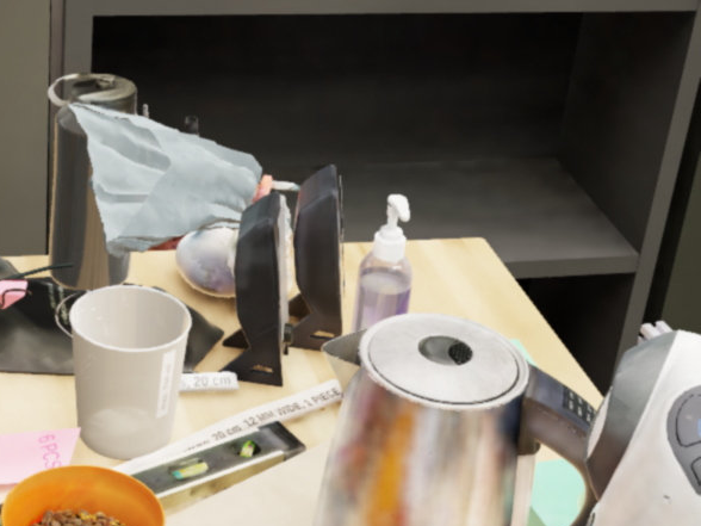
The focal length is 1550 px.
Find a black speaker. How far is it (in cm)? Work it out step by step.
Position in the image: (268, 346)
Edges: (251, 382), (279, 194)
Size in pixels = sqrt((279 - 251)^2 + (382 - 194)^2) = 190 px
Real size ≈ 17.4 cm
Distance = focal length * real size / size in pixels = 1550 * 17.4 / 190 = 141.9 cm
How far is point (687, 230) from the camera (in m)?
2.375
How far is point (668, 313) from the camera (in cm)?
244.7
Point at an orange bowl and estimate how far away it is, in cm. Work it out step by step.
Position in the image: (105, 517)
Edges: (1, 524), (165, 524)
Size in pixels = 165 - 1 = 164 px
Real size ≈ 11.9 cm
Distance = focal length * real size / size in pixels = 1550 * 11.9 / 164 = 112.5 cm
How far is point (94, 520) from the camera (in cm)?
116.6
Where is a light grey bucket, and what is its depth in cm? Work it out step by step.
Position in the image: (106, 323)
Edges: (116, 286), (150, 453)
Size in pixels = sqrt((150 - 116)^2 + (453 - 286)^2) = 170 px
Real size ≈ 14.2 cm
Distance = focal length * real size / size in pixels = 1550 * 14.2 / 170 = 129.5 cm
